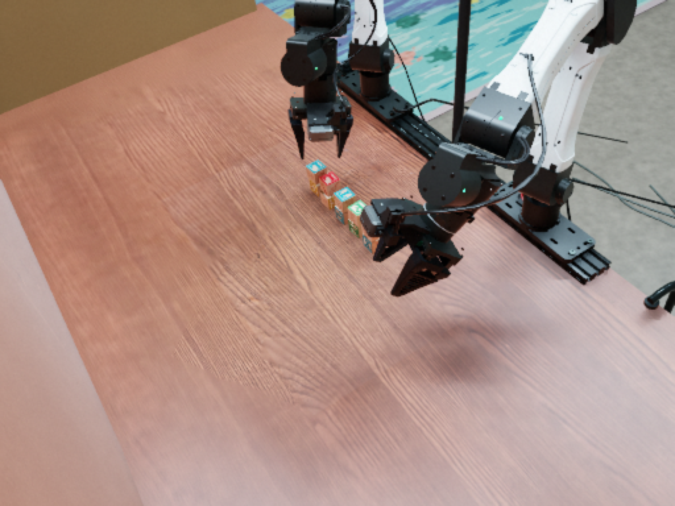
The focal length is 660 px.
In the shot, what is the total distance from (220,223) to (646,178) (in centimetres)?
163.4

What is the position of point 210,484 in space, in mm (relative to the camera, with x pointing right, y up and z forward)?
(-178, -324, 929)

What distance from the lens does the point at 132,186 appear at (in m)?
1.38

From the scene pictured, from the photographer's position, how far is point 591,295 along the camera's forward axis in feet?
3.53

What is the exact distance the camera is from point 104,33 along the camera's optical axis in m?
1.63

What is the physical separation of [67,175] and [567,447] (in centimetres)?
111.7

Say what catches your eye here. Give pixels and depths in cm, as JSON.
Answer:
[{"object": "alphabet block", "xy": [346, 196], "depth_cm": 119.8}]

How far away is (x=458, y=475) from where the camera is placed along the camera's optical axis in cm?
90.2

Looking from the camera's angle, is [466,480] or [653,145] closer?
[466,480]

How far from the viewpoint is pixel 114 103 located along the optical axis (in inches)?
62.61

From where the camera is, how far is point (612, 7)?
844mm

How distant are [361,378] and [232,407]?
0.20 metres

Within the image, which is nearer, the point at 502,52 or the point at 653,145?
the point at 653,145

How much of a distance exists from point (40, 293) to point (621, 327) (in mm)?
903

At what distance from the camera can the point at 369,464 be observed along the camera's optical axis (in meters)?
0.93

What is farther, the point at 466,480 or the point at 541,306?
the point at 541,306

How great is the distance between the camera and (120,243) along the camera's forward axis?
4.164ft

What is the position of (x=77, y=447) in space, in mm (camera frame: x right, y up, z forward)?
(-271, -202, 691)
